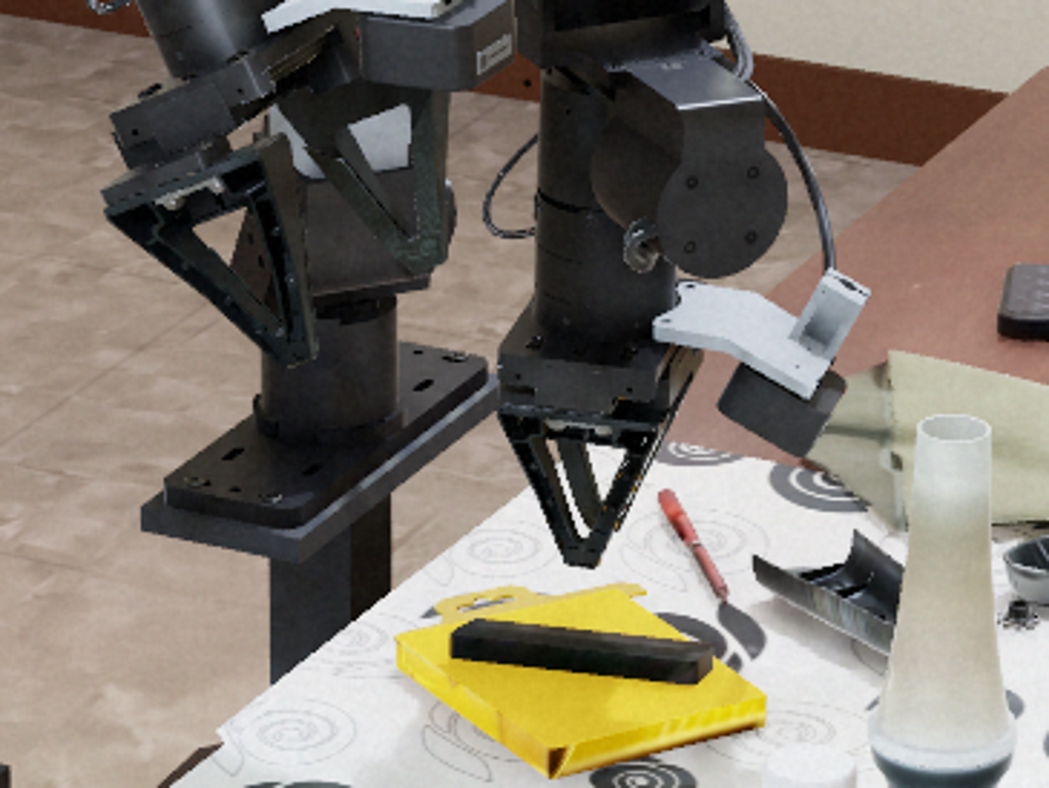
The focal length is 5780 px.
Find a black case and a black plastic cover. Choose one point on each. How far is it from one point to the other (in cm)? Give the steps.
Black case: at (498, 648), depth ≈ 237.4 cm
Black plastic cover: at (826, 593), depth ≈ 242.0 cm
Difference across the image ≈ 14.0 cm
Depth difference = 242.0 − 237.4 = 4.6 cm
Straight-line distance = √(difference across the image² + depth difference²) = √(14.0² + 4.6²) = 14.7 cm
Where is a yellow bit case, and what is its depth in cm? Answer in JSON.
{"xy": [561, 723], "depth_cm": 232.5}
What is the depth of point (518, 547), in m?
2.522
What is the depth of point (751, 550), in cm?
251.7
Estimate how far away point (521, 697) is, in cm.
234.8
